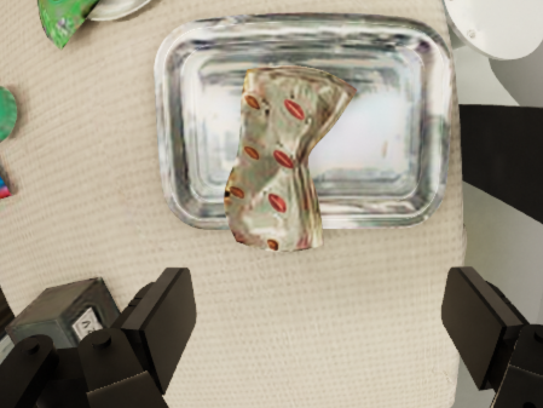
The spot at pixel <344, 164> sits 0.319 m from the camera.
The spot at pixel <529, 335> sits 0.060 m from the camera.
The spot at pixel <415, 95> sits 0.295 m from the camera.
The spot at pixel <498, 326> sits 0.068 m from the camera.
